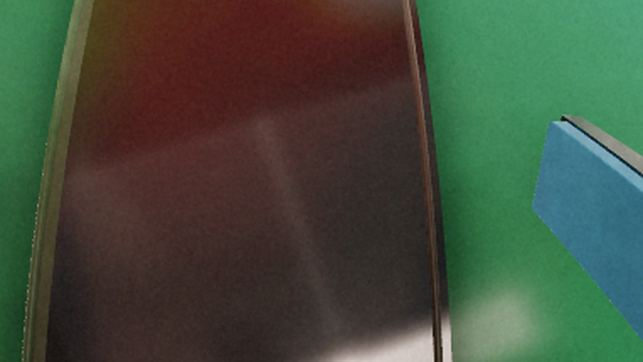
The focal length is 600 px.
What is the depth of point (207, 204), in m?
0.114
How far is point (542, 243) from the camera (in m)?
0.124
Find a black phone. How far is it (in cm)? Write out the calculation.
Pixel: (303, 233)
Edges: (30, 269), (445, 269)
Size in pixels = 445 - 30 = 415 px
Real size ≈ 8.1 cm
Distance from the camera = focal length × real size / size in pixels = 600 × 8.1 / 415 = 11.7 cm
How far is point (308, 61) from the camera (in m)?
0.124
